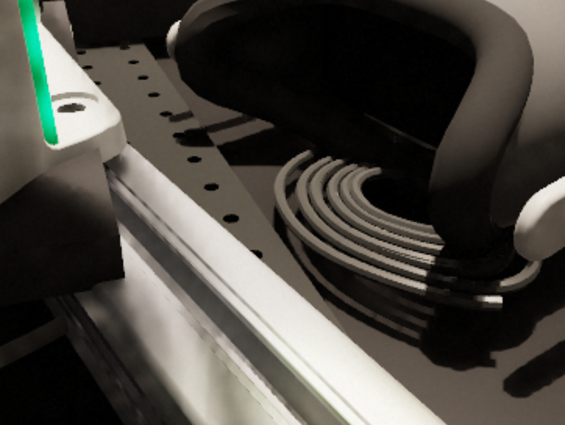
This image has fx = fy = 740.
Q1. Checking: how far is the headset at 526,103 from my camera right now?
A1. ~8.5 in.

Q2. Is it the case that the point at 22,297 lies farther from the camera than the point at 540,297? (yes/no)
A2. No.

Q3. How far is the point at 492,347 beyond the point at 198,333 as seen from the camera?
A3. ~2.7 in.

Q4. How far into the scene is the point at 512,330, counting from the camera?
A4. ~9.4 in.

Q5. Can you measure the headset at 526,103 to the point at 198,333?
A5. ~4.8 in.

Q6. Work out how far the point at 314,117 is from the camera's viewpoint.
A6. ~12.8 in.

